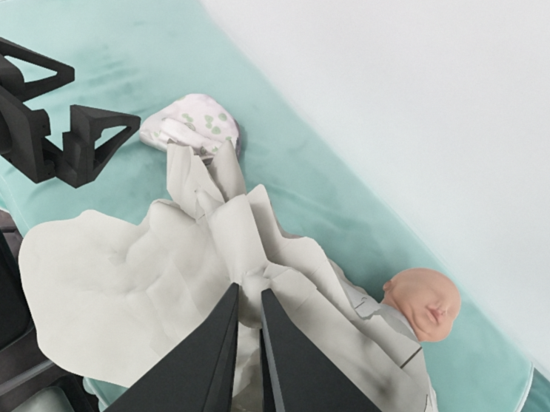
[INFO] closer: the spot at x=192, y=220 or the spot at x=135, y=157: the spot at x=192, y=220
[INFO] the spot at x=101, y=168 camera depth: 223 mm
[INFO] point-to-point distance the spot at x=430, y=339–the spot at x=101, y=168: 466 mm
[INFO] the spot at x=108, y=198 camera range: 415 mm
[INFO] the spot at x=430, y=339-the spot at x=78, y=410 closer to camera: the spot at x=430, y=339
[INFO] depth at the spot at x=451, y=311: 385 mm
[INFO] est. distance the spot at x=451, y=311 to the spot at x=192, y=220: 414 mm
